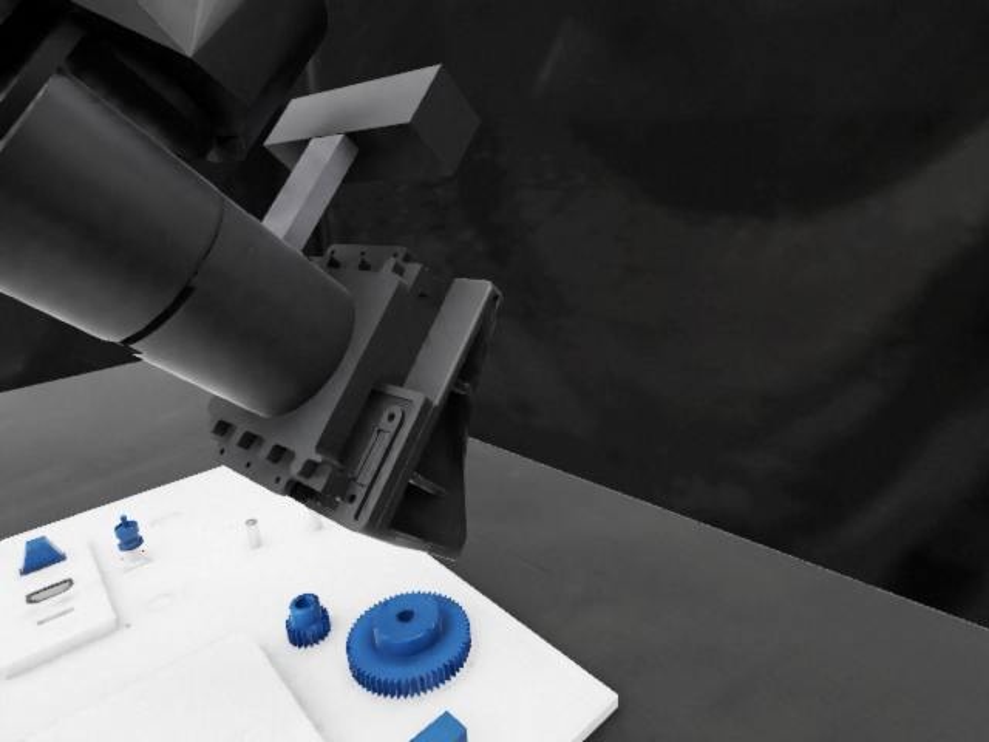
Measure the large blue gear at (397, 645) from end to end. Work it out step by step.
Actual size ≈ 6.1 cm
Edges: (346, 652), (471, 637)
Apparent size = √((471 - 346)² + (652 - 637)²) = 126 px
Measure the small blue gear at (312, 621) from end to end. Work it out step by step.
Actual size ≈ 2.2 cm
Edges: (286, 621), (330, 621)
Apparent size = 330 - 286 = 44 px
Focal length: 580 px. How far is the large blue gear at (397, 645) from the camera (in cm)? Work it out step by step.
Depth = focal length × actual size / apparent size = 580 × 6.1 / 126 = 28.1 cm
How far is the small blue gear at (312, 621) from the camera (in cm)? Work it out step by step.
Depth = focal length × actual size / apparent size = 580 × 2.2 / 44 = 29.0 cm
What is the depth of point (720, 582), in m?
0.341
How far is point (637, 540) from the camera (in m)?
0.384
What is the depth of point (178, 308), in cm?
16.1
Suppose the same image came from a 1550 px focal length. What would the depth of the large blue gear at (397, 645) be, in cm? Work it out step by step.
Depth = focal length × actual size / apparent size = 1550 × 6.1 / 126 = 75.0 cm
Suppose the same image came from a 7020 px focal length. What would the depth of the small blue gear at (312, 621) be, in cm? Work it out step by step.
Depth = focal length × actual size / apparent size = 7020 × 2.2 / 44 = 351.0 cm
